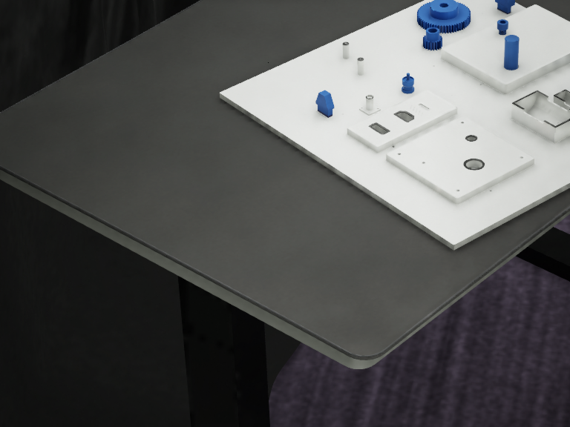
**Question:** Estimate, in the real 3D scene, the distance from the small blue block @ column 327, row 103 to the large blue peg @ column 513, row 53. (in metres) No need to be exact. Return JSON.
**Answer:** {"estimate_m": 0.2}

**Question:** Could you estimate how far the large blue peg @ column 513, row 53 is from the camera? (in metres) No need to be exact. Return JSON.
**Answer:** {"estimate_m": 2.2}

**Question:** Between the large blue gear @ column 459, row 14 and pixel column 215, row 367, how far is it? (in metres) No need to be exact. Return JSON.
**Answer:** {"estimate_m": 0.5}

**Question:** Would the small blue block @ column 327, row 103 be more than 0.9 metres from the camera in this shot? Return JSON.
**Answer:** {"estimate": true}

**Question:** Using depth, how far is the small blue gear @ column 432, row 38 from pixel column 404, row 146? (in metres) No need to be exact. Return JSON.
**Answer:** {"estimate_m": 0.2}

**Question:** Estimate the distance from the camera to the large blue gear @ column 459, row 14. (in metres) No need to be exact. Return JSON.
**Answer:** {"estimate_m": 2.3}

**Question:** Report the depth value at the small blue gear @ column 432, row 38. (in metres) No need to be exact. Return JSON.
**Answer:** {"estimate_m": 2.3}

